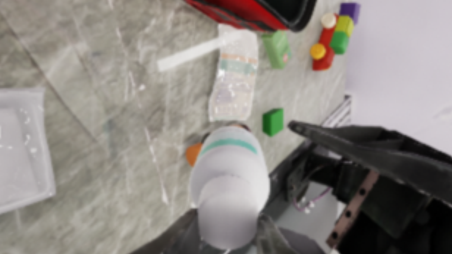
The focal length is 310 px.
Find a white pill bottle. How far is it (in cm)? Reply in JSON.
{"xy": [209, 165], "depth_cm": 15.9}
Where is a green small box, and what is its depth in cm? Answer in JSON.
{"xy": [275, 55], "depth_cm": 47.5}
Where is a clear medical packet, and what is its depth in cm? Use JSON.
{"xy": [223, 100], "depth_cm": 40.5}
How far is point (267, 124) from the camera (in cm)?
51.4
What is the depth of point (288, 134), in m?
0.613
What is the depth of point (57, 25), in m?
0.245
